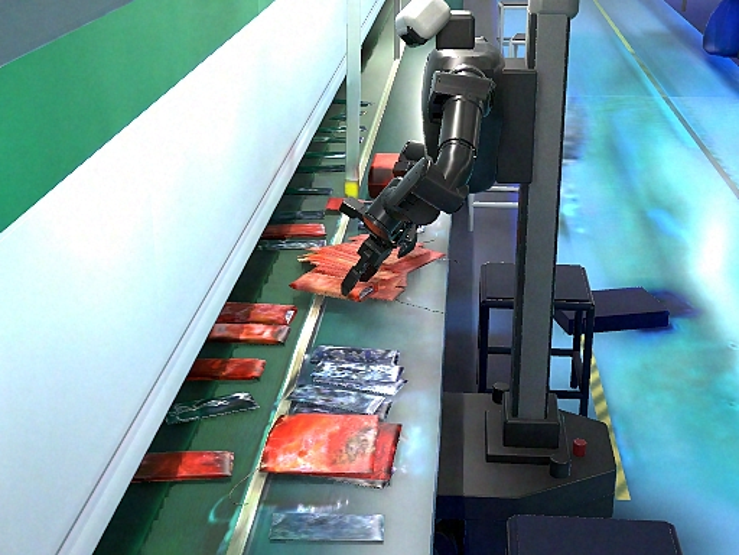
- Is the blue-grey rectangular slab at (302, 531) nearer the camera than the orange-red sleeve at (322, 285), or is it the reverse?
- the blue-grey rectangular slab
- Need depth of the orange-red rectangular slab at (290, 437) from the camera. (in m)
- approximately 2.26 m
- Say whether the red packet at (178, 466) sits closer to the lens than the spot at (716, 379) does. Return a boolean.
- true
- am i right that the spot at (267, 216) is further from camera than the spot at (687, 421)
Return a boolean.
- false
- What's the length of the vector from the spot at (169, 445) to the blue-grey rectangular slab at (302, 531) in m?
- approximately 0.42 m
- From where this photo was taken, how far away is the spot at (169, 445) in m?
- approximately 2.28 m
